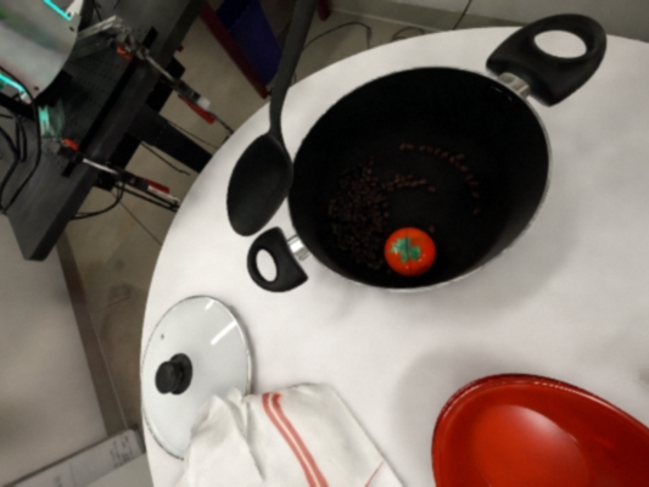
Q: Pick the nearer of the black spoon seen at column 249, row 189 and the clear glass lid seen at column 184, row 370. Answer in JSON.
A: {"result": "black spoon"}
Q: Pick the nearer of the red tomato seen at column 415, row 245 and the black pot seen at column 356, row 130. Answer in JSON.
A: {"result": "red tomato"}
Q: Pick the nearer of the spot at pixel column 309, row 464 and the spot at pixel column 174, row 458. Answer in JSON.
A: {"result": "spot at pixel column 309, row 464"}
